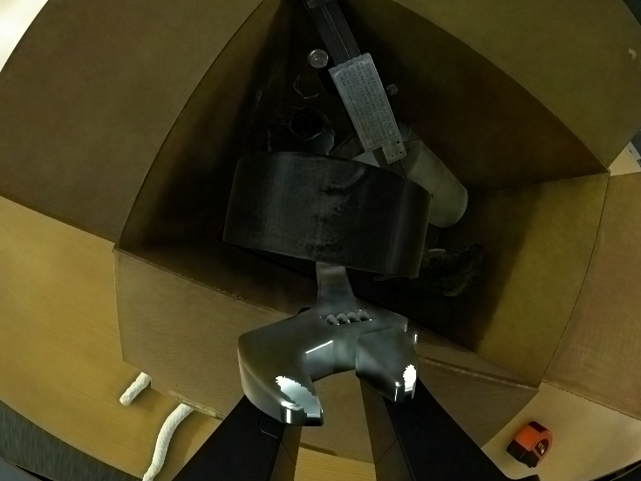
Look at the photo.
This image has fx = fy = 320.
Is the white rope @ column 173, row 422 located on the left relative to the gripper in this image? Yes.
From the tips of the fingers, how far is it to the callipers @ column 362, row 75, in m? The gap from the gripper tips to the callipers @ column 362, row 75 is around 0.133m.
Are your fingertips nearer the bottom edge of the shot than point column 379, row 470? No.
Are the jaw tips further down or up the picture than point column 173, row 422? In the picture, the jaw tips appear further up.
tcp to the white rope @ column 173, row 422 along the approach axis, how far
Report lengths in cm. In the gripper's forward direction, the gap from the tips to the white rope @ column 173, row 422 measures 2.9cm.
